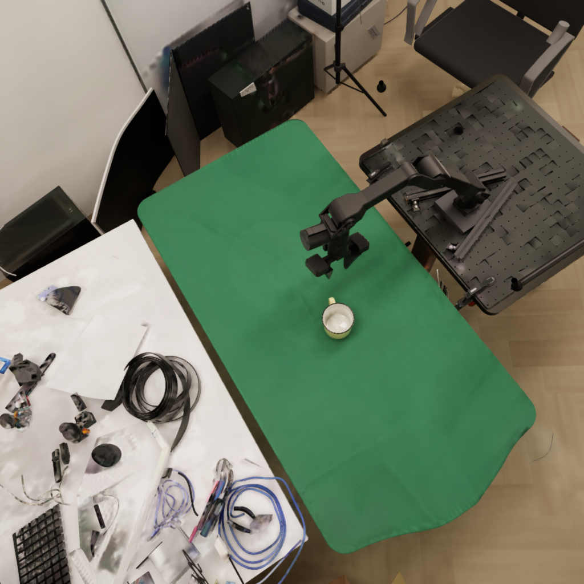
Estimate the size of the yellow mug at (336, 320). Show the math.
True size ≈ 11.3 cm
Edges: (330, 337), (344, 304)
Size in the image = √((344 - 330)² + (337 - 304)²) = 36 px
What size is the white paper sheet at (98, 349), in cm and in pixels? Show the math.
True size ≈ 26.2 cm
Edges: (78, 394), (113, 318)
Size in the image = √((113 - 78)² + (394 - 318)²) = 84 px
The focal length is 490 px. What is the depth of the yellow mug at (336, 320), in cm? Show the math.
Depth = focal length × true size / size in the image = 490 × 11.3 / 36 = 153.8 cm
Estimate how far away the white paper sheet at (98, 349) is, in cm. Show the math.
Depth = focal length × true size / size in the image = 490 × 26.2 / 84 = 152.8 cm
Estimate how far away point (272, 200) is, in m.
1.70
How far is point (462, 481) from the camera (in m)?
1.32
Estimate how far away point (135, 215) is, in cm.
241.3
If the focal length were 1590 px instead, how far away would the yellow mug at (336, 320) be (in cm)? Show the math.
Depth = focal length × true size / size in the image = 1590 × 11.3 / 36 = 499.1 cm
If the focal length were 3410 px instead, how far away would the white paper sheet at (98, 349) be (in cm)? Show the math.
Depth = focal length × true size / size in the image = 3410 × 26.2 / 84 = 1063.6 cm
